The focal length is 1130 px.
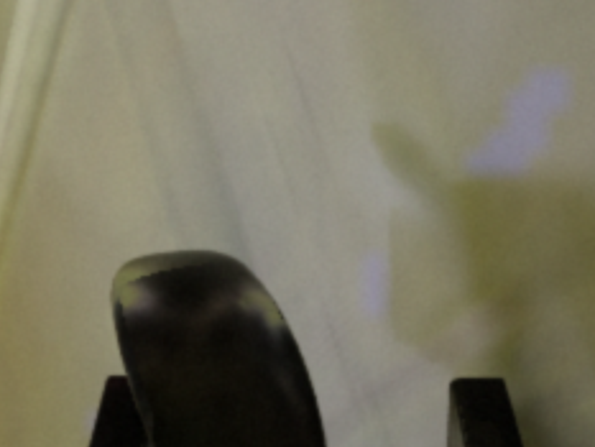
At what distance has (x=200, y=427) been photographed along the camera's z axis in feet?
0.478

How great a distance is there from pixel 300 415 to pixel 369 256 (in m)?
0.062

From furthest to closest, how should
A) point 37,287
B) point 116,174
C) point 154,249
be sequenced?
point 37,287 > point 116,174 > point 154,249

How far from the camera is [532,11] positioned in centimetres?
15.5

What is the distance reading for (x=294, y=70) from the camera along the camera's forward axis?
22.3 cm

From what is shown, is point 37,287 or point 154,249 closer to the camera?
point 154,249

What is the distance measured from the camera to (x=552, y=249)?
0.159 metres

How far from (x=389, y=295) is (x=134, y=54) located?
0.146 m

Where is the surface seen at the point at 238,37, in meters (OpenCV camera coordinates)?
(-0.013, -0.041, 0.245)

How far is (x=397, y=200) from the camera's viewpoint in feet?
0.642

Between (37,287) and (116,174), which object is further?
(37,287)

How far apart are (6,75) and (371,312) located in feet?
1.005

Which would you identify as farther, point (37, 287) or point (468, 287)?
point (37, 287)

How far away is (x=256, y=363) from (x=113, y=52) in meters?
0.198

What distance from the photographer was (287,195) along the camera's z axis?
0.773ft

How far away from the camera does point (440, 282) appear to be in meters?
0.187

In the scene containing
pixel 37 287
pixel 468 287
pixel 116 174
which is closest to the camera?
pixel 468 287

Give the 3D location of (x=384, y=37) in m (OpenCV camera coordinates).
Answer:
(0.015, -0.032, 0.190)

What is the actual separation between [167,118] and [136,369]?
169 mm

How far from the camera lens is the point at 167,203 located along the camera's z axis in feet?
1.013

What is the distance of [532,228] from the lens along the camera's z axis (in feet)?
0.533

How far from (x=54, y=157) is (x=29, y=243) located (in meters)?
0.076

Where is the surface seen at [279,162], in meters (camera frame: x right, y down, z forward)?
(-0.004, -0.013, 0.236)
